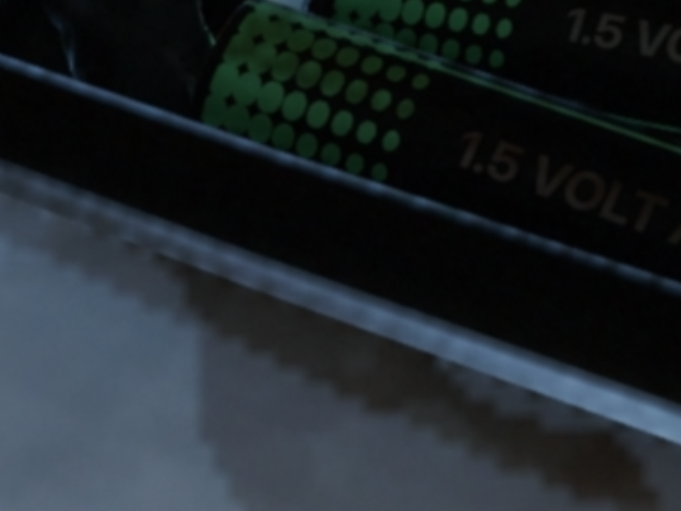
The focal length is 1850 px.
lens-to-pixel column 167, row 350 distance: 16.5 centimeters
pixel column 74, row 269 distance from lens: 17.0 centimeters
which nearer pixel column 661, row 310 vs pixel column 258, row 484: pixel column 661, row 310
